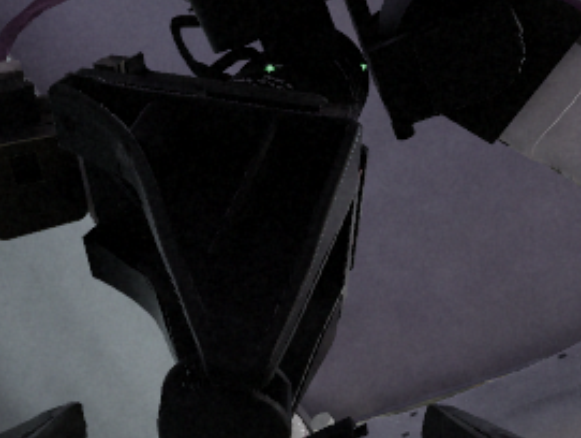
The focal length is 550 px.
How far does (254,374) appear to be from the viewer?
106mm

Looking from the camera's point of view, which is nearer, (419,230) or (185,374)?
(185,374)

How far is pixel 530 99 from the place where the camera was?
9.54 inches

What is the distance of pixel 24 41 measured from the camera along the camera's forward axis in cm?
53.2

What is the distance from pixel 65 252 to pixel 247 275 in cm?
34.5

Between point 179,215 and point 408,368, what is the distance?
0.661 metres

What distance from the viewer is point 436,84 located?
22.3 centimetres

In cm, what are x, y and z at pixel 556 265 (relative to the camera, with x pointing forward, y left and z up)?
(67.0, -31.0, -5.6)

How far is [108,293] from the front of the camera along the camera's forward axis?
1.502ft

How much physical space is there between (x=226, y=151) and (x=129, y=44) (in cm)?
41.6

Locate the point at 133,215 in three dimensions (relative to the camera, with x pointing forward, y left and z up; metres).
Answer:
(0.208, 0.060, 0.001)

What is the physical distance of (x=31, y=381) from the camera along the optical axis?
33.8cm

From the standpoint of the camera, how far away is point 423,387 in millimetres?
767

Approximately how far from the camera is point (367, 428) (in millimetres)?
393

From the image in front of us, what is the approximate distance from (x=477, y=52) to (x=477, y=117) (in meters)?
0.033

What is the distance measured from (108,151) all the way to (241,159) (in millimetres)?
41

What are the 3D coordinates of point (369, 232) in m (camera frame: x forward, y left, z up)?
(0.644, -0.089, -0.017)

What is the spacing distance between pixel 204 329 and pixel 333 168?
2.14 inches

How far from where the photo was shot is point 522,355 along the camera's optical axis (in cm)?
74.0

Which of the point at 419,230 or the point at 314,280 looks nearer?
the point at 314,280
